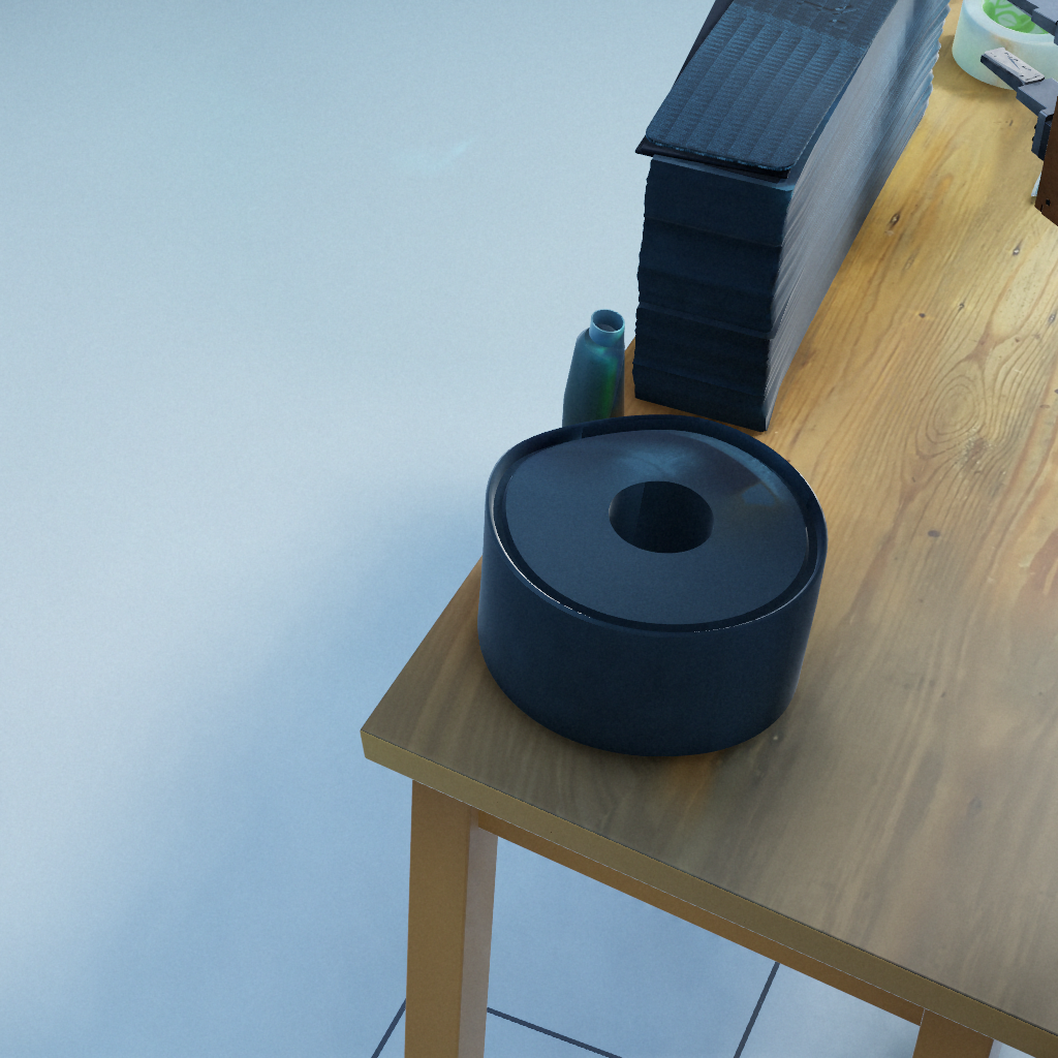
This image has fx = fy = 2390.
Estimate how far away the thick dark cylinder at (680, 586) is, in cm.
132.9
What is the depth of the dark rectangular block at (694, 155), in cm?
146.0
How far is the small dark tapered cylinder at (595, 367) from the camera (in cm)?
152.1
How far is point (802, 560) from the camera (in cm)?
133.7
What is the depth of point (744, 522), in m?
1.357
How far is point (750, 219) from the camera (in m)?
1.468
